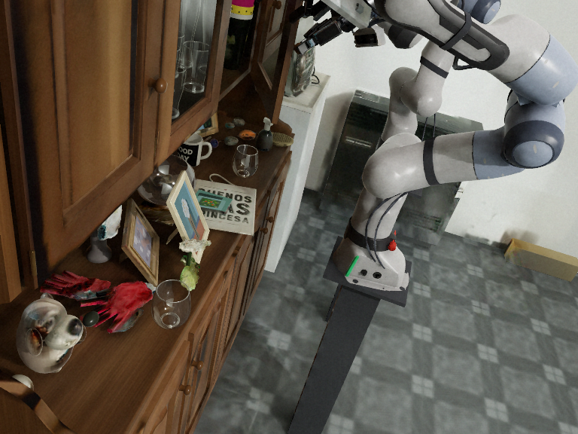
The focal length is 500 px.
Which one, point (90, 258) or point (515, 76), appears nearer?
point (515, 76)

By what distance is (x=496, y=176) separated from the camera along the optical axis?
109.8 centimetres

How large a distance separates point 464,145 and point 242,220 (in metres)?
0.654

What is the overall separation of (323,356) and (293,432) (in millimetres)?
422

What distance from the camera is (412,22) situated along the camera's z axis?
31.81 inches

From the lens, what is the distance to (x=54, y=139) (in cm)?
59.4

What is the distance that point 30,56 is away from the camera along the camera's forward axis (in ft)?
1.669

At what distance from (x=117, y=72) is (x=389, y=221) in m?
0.784

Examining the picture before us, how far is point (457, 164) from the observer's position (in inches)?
43.41

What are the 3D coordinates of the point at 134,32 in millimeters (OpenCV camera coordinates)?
(-218, -260, 708)

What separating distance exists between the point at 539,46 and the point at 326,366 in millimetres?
1093

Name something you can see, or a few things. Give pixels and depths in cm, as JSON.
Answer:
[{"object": "red glove", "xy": [135, 294], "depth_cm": 110.2}, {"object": "teal card", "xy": [211, 200], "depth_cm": 148.6}, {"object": "glass door", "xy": [269, 39], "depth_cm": 133.0}]

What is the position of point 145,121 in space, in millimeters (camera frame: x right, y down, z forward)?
(-238, -158, 832)

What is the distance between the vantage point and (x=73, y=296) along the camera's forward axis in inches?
41.60

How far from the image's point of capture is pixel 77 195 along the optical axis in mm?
689

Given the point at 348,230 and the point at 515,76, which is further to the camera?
the point at 348,230

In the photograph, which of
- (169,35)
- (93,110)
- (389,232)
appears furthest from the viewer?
(389,232)

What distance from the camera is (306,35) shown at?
119.8cm
